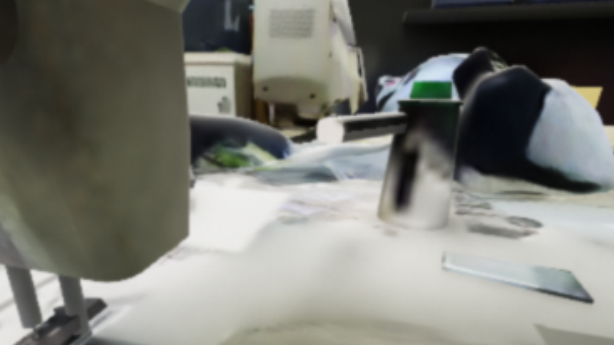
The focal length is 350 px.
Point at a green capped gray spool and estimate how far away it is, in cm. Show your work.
Location: (425, 163)
Opposite edges: (410, 229), (435, 80)
Size in the image = sqrt((435 - 410)^2 + (229 - 80)^2) = 151 px
Real size: about 12.4 cm
Distance = focal length * real size / size in the image = 350 * 12.4 / 151 = 28.7 cm
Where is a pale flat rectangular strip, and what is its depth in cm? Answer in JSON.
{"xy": [573, 288], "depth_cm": 21.5}
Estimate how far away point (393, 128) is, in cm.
28.2
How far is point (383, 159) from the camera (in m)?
0.484
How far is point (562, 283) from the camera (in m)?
0.220
